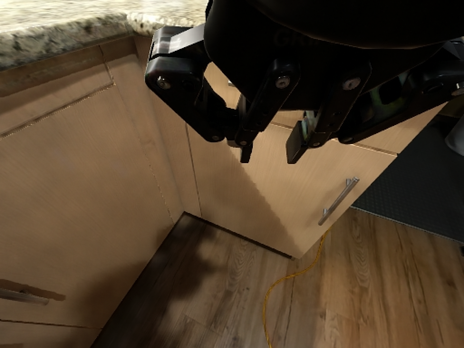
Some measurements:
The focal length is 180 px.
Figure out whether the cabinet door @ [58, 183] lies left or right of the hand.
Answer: left
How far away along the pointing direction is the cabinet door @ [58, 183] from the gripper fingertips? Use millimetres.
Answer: about 175 mm
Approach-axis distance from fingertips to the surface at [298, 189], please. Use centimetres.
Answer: about 33.3 cm
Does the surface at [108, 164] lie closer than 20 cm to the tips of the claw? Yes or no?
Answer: no
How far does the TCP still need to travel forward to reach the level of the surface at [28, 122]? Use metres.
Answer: about 0.089 m
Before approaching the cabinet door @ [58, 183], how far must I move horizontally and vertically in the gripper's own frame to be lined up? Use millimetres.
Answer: left by 352 mm, up by 20 mm
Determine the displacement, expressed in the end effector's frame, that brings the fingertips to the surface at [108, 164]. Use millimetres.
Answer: left by 316 mm, up by 85 mm, forward by 242 mm
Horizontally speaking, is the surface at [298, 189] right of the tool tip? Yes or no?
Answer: yes
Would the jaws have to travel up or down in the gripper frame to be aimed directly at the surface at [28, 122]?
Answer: up
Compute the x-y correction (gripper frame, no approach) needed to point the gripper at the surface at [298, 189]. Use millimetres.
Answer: right by 151 mm, up by 47 mm
